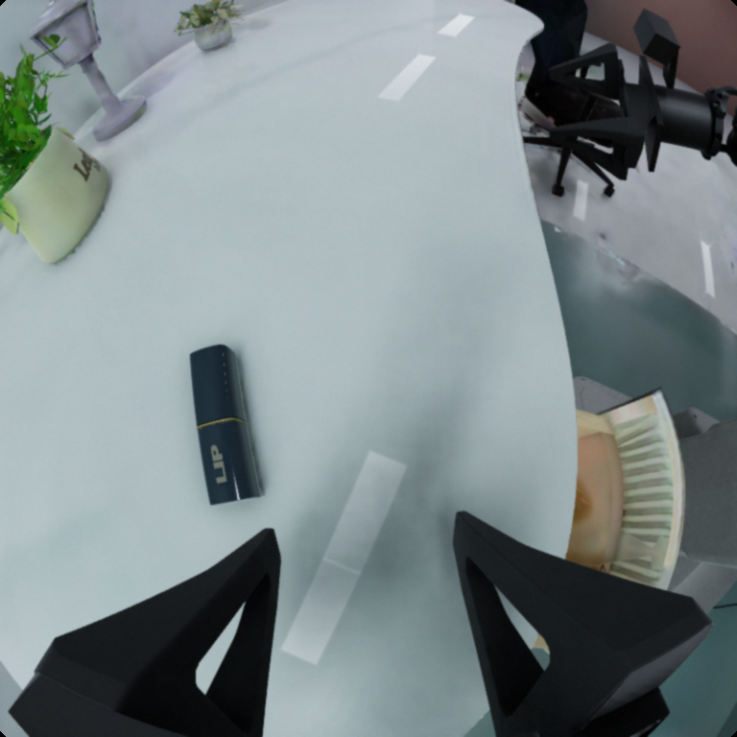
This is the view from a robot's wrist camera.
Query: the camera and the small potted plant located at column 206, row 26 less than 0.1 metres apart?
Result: no
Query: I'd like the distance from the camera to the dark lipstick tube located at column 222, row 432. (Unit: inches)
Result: about 5.6 inches
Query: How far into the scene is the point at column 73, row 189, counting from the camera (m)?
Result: about 0.189 metres
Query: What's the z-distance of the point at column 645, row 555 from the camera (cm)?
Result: about 21.0 centimetres
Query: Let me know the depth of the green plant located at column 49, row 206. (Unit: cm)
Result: about 17.3 centimetres
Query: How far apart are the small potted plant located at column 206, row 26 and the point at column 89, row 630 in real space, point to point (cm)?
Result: about 59.4 centimetres
